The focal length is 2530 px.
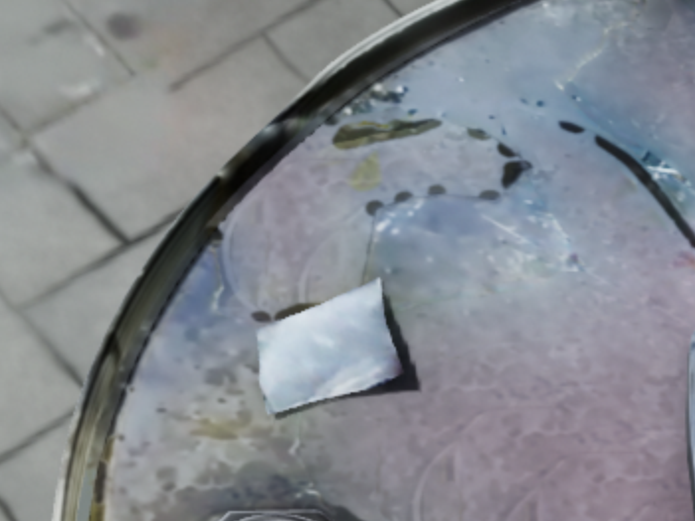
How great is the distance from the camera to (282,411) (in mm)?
879

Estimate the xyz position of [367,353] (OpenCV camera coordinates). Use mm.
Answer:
(7, 32, 881)

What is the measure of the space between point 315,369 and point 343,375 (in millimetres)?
10

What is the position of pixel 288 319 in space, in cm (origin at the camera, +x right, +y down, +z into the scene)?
(-2.1, 2.1, 89.5)

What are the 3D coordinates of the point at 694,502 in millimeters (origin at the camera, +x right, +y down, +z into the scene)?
(117, 82, 857)

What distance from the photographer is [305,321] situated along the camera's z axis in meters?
0.894

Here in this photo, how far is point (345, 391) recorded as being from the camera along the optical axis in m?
0.884

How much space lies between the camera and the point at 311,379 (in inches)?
34.69

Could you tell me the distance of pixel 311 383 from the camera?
0.882 metres

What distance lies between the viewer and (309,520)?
84.4 centimetres

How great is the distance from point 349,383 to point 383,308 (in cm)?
3.2

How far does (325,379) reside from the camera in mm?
882

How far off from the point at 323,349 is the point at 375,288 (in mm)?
37

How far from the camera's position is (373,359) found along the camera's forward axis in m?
0.882

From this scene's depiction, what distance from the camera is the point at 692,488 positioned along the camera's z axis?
2.823ft
